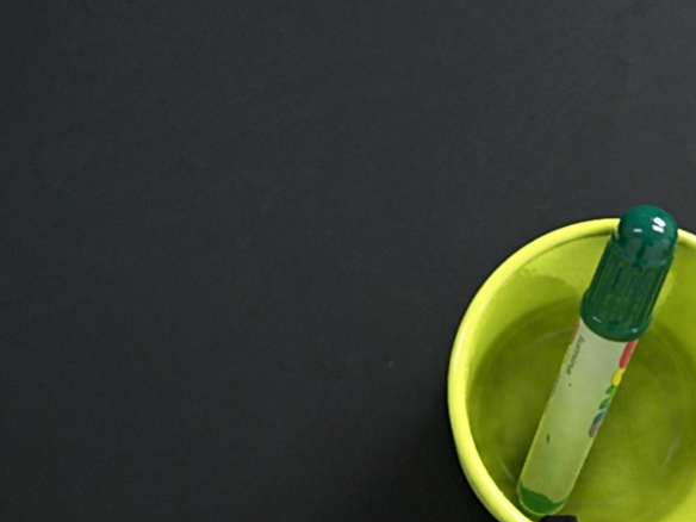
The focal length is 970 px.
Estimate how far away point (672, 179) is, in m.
0.344
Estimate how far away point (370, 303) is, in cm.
33.6
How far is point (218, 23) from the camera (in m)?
0.359
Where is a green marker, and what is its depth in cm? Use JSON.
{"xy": [590, 402], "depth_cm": 26.2}
